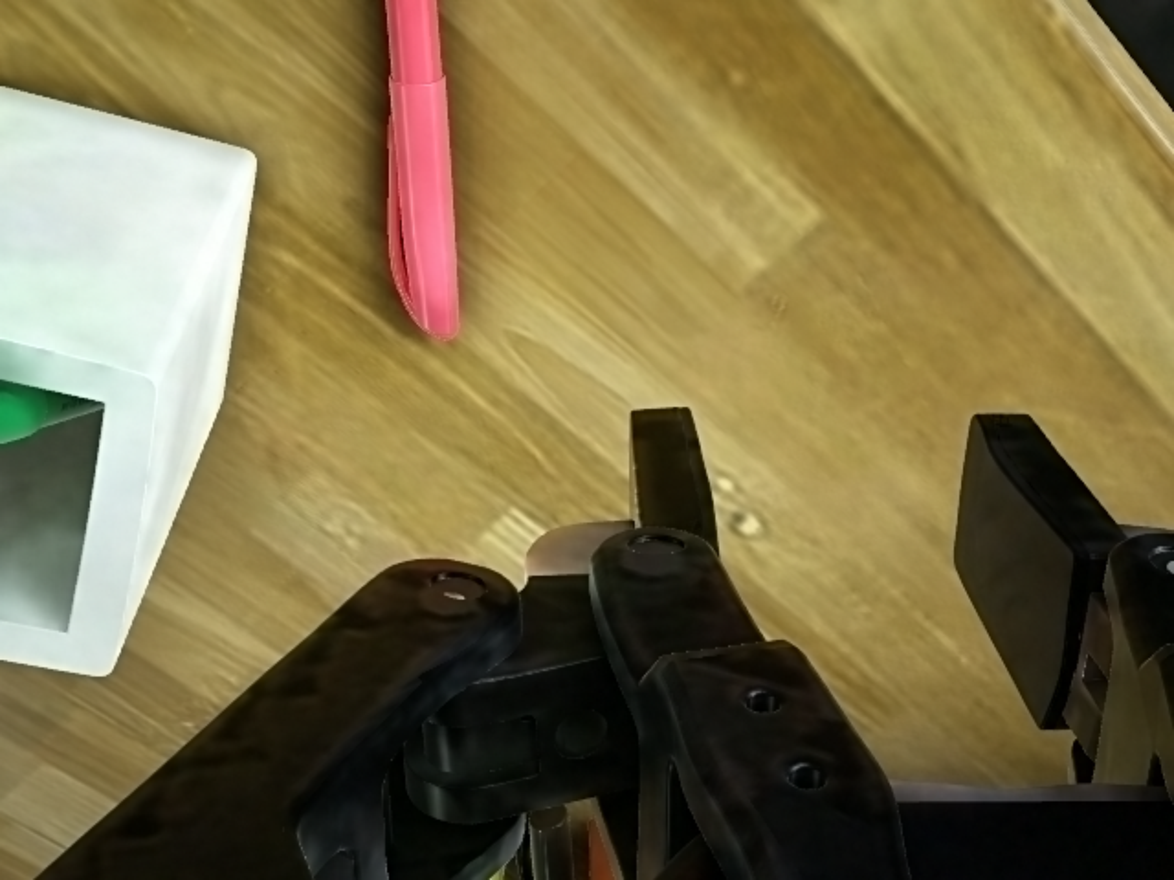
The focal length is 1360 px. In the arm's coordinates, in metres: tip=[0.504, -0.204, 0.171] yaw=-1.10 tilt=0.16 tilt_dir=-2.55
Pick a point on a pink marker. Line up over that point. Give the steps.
Pink marker: at (408, 55)
Spot straight below the gripper: (712, 95)
Gap right in the image ≈ -0.063 m
Gap up in the image ≈ 0.012 m
Image right, in the arm's axes = (cos(yaw), sin(yaw)) = (cos(-1.10), sin(-1.10)) = (0.454, -0.891)
Image up, in the arm's axes = (-sin(yaw), cos(yaw)) = (0.891, 0.454)
Move = gap right × image right + gap up × image up = -0.063 × (0.454, -0.891) + 0.012 × (0.891, 0.454) = (-0.018, 0.062) m
Goal = tip + move = (0.504, -0.204) + (-0.018, 0.062) = (0.486, -0.142) m
Distance to move = √((-0.018)² + 0.062²) = 0.065 m
Already lined up (within 0.02 m)? 0.065 ≥ 0.02, so no
